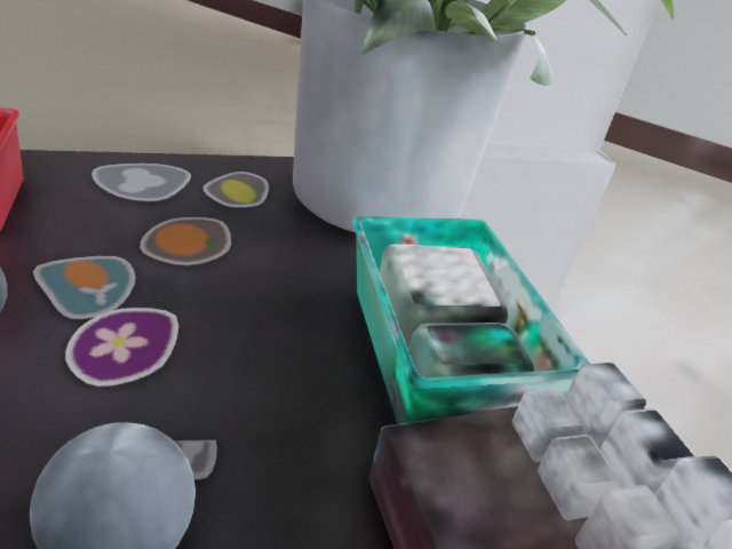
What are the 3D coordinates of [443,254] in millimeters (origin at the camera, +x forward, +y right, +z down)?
(366, 48, -12)

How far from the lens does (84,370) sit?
0.999 ft

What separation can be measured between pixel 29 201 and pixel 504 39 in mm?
351

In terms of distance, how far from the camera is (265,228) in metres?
0.447

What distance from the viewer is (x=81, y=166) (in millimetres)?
482

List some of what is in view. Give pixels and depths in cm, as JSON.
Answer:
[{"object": "sticker", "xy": [230, 190], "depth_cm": 48.4}, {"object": "small pale block", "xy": [571, 471], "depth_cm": 22.5}]

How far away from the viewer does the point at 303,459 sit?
0.926 ft

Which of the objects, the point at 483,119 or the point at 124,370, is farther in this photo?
the point at 483,119

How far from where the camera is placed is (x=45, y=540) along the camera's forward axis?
0.196 m

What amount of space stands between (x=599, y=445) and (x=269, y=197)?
326 mm

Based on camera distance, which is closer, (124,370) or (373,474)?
(373,474)

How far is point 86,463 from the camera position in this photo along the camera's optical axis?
0.201m

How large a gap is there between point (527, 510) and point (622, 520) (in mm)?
42

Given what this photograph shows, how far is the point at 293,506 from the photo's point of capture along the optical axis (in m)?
0.261

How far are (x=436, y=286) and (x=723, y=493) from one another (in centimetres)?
17.3

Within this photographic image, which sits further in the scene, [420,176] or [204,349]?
[420,176]

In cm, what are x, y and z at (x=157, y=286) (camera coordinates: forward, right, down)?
(37.1, -13.1, 0.8)

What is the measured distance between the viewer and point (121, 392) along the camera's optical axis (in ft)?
0.978
